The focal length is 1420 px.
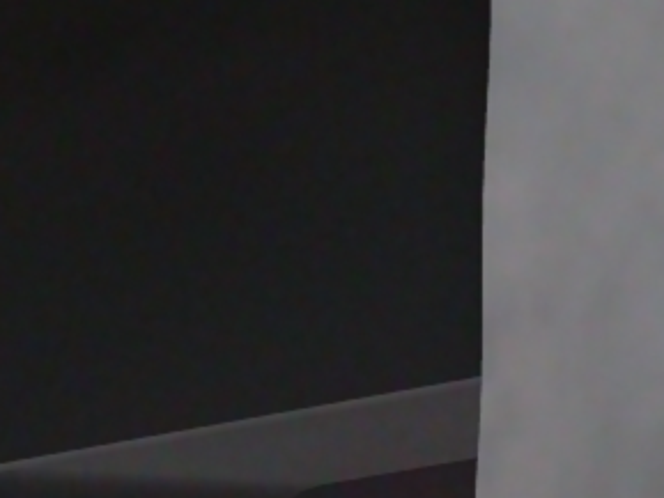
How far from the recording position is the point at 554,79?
0.104m

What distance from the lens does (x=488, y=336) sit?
0.115 meters

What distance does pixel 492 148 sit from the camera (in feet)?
0.351

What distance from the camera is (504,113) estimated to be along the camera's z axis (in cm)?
10.5

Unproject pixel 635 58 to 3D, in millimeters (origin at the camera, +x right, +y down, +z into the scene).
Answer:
(22, -14, 103)

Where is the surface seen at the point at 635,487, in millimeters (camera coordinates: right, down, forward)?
(27, 21, 123)

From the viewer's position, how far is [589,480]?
123mm

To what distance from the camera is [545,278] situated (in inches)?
4.43

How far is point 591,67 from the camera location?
0.103m

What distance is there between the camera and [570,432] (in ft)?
0.396

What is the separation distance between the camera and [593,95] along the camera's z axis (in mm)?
104

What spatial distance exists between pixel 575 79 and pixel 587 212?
0.037 ft

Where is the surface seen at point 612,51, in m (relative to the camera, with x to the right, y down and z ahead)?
(0.020, -0.014, 0.102)
